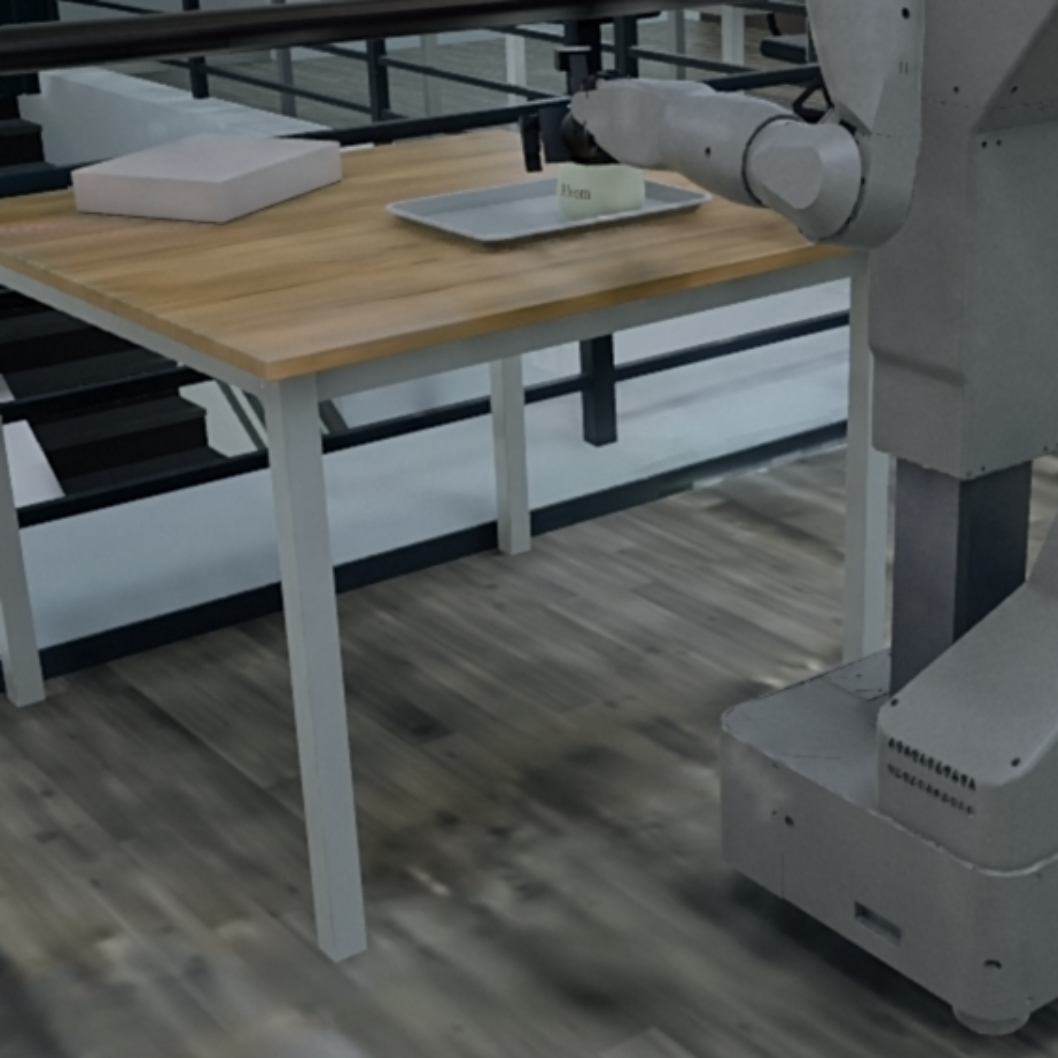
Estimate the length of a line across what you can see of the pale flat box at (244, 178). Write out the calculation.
Actual size ~ 39.2 cm
Endpoints: (73, 178), (341, 178)
Apparent size = 341 - 73 = 268 px
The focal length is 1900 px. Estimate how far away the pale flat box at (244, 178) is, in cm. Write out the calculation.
Distance from the camera = focal length * actual size / apparent size = 1900 * 39.2 / 268 = 277.9 cm
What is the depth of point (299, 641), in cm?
215.4
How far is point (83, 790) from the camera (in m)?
2.71
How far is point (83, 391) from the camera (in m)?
3.06
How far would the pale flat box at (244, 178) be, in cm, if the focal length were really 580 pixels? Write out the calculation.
Distance from the camera = focal length * actual size / apparent size = 580 * 39.2 / 268 = 84.8 cm
